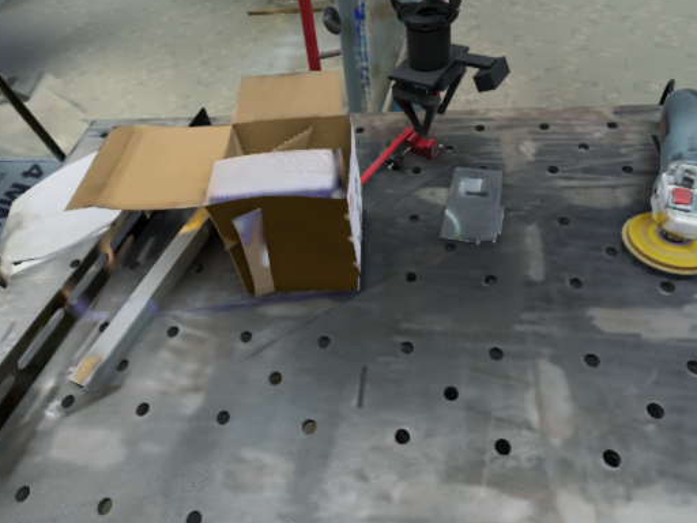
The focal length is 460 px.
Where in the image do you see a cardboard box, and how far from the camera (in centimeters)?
[300, 192], 46.7 centimeters

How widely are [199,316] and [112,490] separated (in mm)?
211

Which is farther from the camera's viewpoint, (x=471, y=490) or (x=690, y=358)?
(x=690, y=358)

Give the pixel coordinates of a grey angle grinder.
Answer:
(693,200)

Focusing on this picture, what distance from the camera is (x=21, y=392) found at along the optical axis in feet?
1.854

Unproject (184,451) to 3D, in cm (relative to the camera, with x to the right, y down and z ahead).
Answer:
(-17.8, 20.6, 51.0)

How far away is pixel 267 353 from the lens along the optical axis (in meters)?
0.567

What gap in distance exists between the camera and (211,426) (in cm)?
52.2

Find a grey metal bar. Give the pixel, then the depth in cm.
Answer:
(169, 266), 62.7 cm

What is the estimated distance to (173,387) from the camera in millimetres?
555

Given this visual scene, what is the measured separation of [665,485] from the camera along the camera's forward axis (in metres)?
0.442

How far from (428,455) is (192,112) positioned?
2.230 m

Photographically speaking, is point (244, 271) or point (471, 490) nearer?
point (471, 490)

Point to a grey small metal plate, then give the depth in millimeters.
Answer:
(473, 213), 653 millimeters

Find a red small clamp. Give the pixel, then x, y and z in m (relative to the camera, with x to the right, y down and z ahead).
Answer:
[426,146], at (0.120, -0.178, 0.711)

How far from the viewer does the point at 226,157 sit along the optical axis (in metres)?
0.535

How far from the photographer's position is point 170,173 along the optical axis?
52.0 centimetres

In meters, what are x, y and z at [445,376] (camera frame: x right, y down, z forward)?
(0.108, 0.127, 0.525)

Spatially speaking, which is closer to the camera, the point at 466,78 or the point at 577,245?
the point at 577,245

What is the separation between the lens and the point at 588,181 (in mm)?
666

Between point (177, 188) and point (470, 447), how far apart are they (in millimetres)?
411

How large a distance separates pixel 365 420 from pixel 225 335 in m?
0.207
